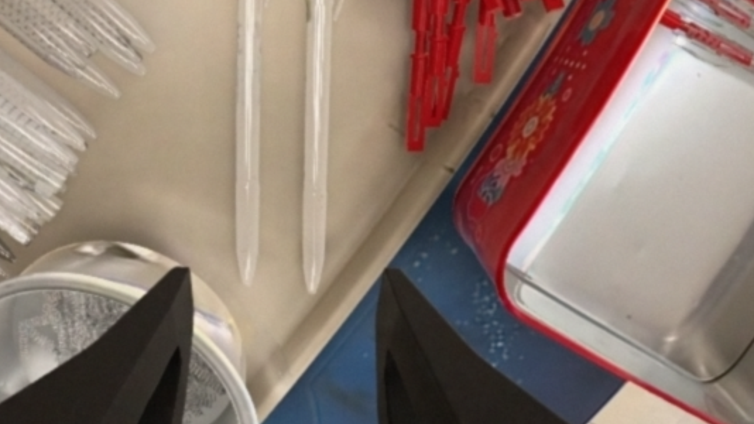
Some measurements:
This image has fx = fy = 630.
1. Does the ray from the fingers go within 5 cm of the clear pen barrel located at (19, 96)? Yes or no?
no
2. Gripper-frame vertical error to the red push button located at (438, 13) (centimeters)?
up: 1.5
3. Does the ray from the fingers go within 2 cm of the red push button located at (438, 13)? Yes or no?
no
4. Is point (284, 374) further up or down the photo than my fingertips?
down
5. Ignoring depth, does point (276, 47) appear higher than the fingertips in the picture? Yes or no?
yes
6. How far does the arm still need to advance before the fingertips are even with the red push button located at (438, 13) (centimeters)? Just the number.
11.5
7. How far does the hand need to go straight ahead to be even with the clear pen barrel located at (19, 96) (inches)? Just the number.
3.9
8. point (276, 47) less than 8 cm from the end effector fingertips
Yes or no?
no
